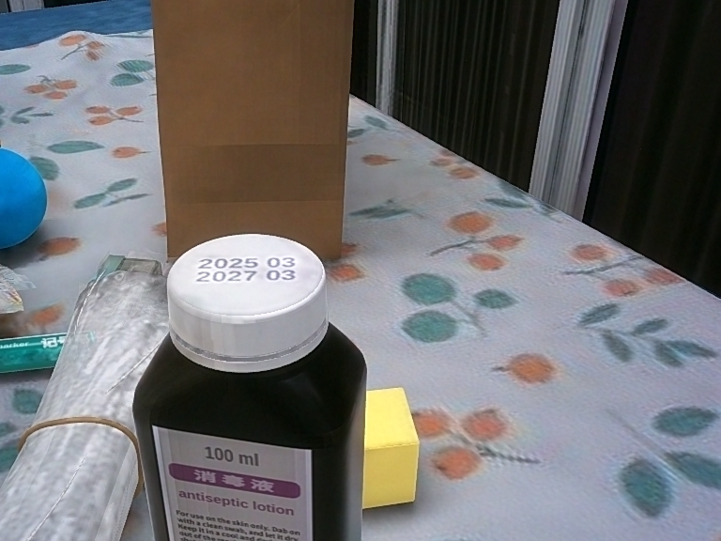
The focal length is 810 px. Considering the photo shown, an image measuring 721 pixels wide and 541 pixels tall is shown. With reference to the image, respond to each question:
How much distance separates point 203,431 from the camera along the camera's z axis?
206 millimetres

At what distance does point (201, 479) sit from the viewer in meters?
0.216

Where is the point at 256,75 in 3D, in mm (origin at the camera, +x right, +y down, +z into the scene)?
(-58, -109, 452)

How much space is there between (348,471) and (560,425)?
20.1 centimetres

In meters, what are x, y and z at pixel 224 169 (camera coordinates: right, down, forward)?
(-0.080, -0.059, 0.477)

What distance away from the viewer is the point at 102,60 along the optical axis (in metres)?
0.821

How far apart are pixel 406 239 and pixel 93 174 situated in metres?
0.247

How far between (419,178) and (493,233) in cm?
9.4

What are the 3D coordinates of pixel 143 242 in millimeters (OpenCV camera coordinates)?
(-141, -18, 525)

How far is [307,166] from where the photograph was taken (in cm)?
48.1

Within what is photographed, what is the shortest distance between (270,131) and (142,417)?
0.938ft

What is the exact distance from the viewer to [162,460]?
215mm

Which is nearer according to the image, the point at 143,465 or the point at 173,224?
the point at 143,465

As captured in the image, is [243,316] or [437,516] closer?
[243,316]

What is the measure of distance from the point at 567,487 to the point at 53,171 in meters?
0.444

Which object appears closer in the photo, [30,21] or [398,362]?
[398,362]

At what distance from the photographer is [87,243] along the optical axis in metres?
0.522

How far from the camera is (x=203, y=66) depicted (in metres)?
0.445

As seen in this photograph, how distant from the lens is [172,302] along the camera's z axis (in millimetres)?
195

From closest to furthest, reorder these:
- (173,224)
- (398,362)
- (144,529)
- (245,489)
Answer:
(245,489), (144,529), (398,362), (173,224)

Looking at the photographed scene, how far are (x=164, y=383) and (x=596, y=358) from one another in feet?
0.949

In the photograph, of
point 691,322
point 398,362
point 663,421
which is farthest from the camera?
point 691,322

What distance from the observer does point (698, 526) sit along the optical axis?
0.339m
